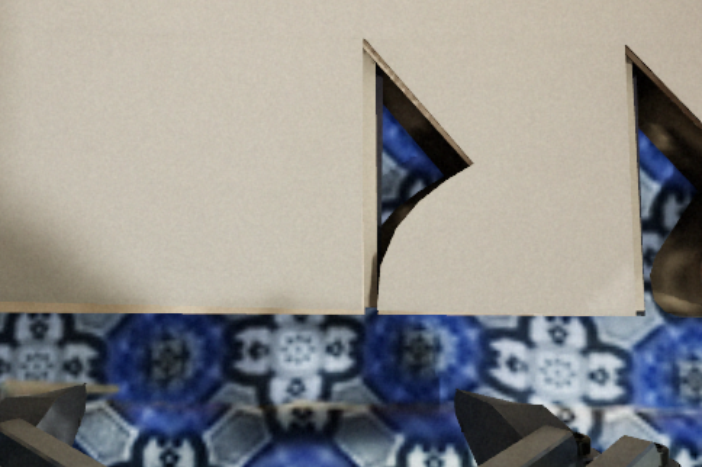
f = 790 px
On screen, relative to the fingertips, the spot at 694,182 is higher.
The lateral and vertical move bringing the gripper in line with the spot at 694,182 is 126 mm right and 57 mm up.
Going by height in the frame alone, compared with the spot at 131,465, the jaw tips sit higher.
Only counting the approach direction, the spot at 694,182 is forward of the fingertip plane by 8 mm.
